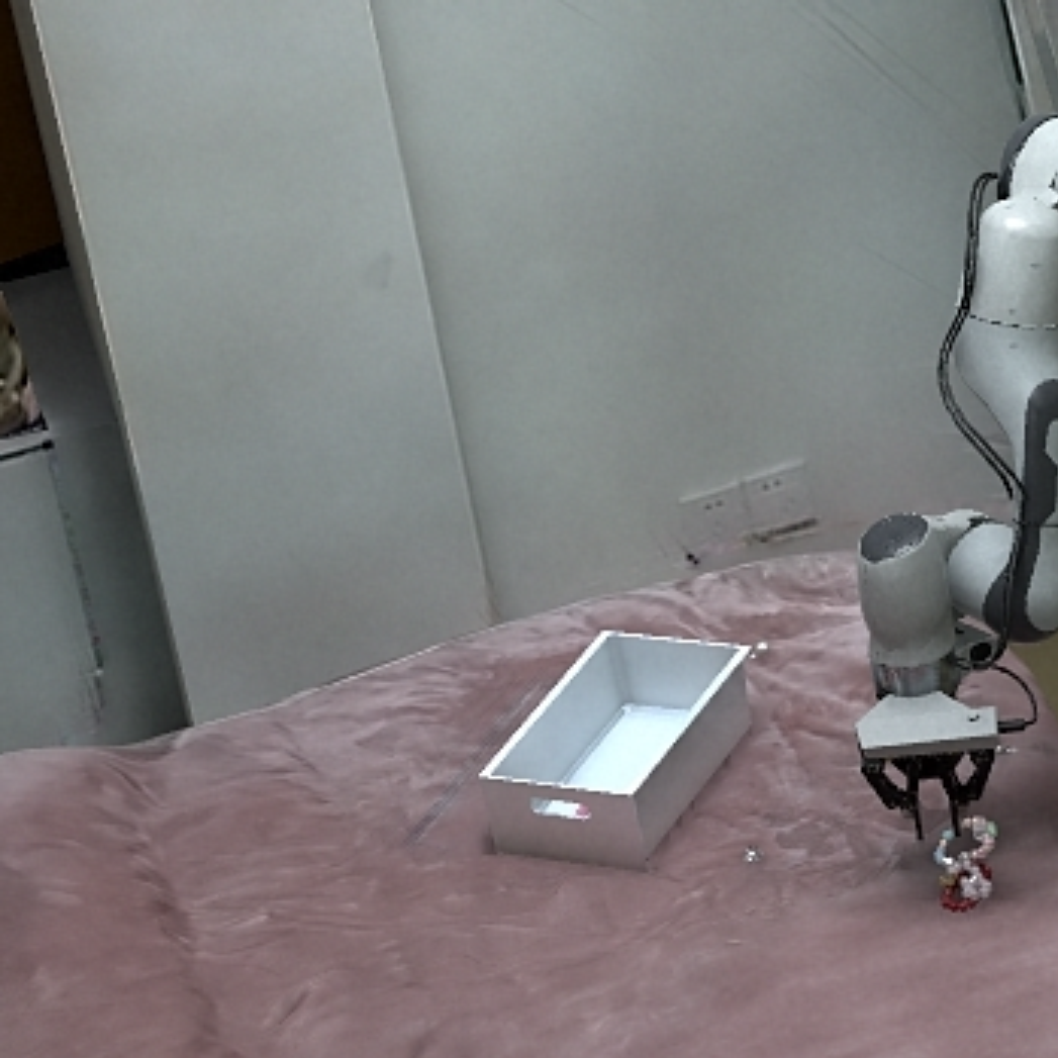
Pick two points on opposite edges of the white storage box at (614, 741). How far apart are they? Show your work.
Actual size ~ 19.6 cm
Opposite edges: (548, 695), (693, 797)
Apparent size = sqrt((693 - 548)**2 + (797 - 695)**2) = 177 px
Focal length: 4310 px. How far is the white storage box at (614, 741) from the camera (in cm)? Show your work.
Depth = focal length * actual size / apparent size = 4310 * 19.6 / 177 = 477.3 cm
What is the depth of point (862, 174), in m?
5.497
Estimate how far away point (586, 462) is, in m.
5.597
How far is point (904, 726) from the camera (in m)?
4.228
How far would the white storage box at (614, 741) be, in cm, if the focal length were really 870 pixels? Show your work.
Depth = focal length * actual size / apparent size = 870 * 19.6 / 177 = 96.3 cm
